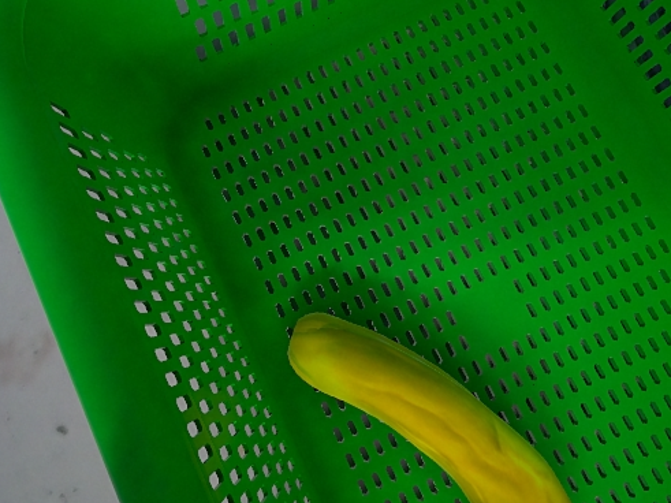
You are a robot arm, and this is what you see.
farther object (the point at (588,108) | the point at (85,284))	The point at (588,108)
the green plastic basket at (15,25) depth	5.0 inches
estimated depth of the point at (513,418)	7.9 inches
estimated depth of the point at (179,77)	8.0 inches
